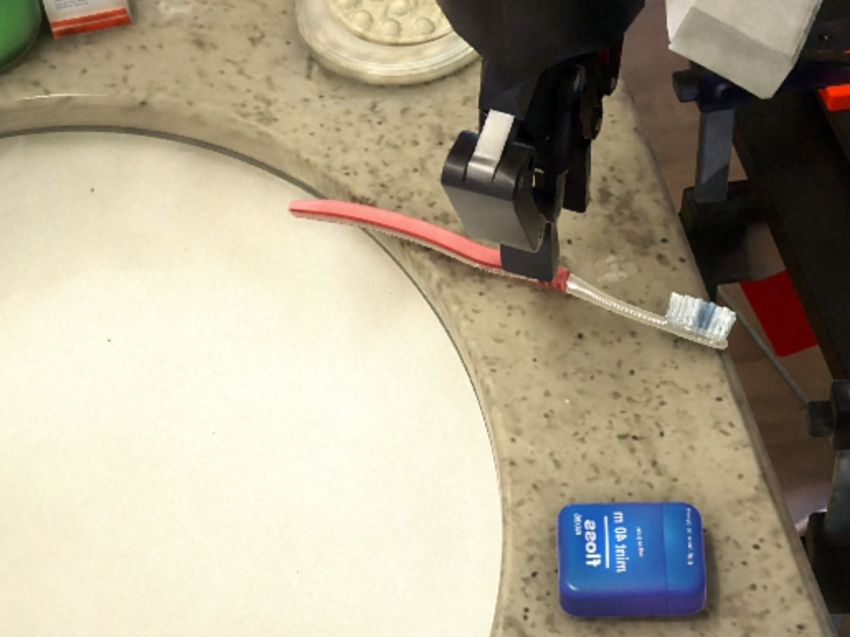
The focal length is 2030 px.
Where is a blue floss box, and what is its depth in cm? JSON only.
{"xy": [644, 550], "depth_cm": 71.4}
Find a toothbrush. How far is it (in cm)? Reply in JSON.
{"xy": [697, 324], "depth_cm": 79.1}
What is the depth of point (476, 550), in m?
0.826
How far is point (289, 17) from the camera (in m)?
0.929
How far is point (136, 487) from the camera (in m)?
0.910
